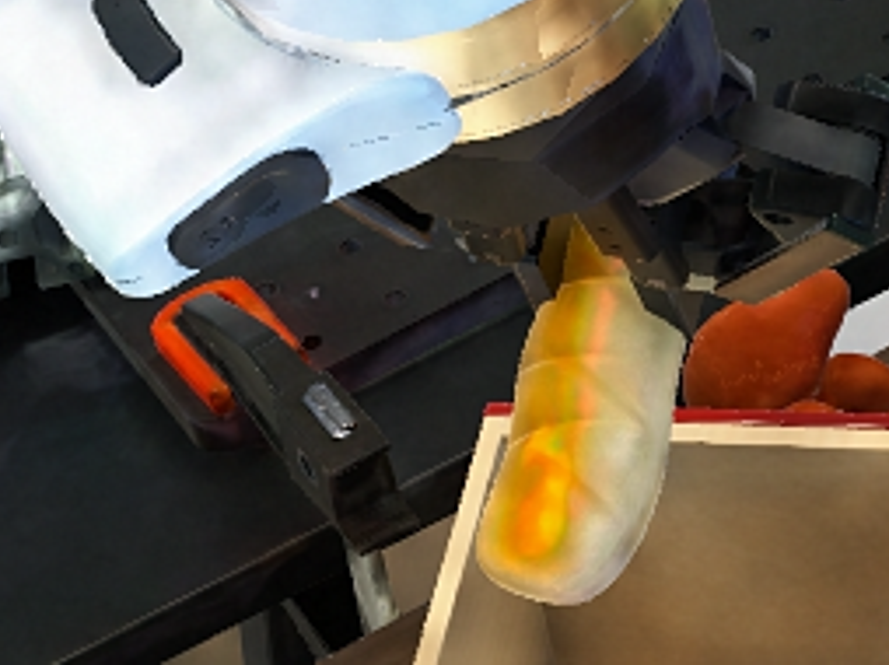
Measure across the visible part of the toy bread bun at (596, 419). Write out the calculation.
Actual span ≈ 3.3 cm
Edge pixels: (515, 399), (671, 438)
Apparent span = sqrt((671 - 515)^2 + (438 - 399)^2) = 161 px
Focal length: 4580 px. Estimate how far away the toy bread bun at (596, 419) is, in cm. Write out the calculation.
Distance from the camera = focal length * actual span / apparent span = 4580 * 3.3 / 161 = 93.9 cm
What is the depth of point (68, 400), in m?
1.20
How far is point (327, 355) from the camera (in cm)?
117.1
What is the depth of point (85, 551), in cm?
115.4
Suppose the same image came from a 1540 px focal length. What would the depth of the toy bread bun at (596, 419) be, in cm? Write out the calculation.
Distance from the camera = focal length * actual span / apparent span = 1540 * 3.3 / 161 = 31.6 cm
